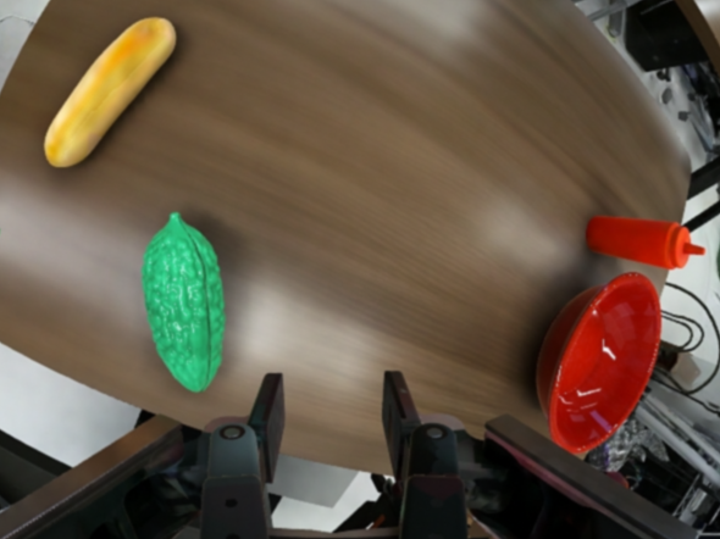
Compute the distance between the fingertips and the yellow bread roll at 117,78. In millimeters, please.
roughly 187 mm
How much left-right adjustment before the fingers are lined up with the red squeeze bottle at 664,249, in millimeters?
234 mm to the right
teleop check: sideways distance from claw to the surface at 153,287, in millimeters?
85 mm to the left
Looking at the image, how far left or right of the fingertips is the green bumpy toy vegetable at 187,271, in millimeters?
68 mm to the left
Which way and how far, horizontally and vertically, to line the fingers up with the surface at 588,85, in millimeters?
226 mm to the right, 188 mm up
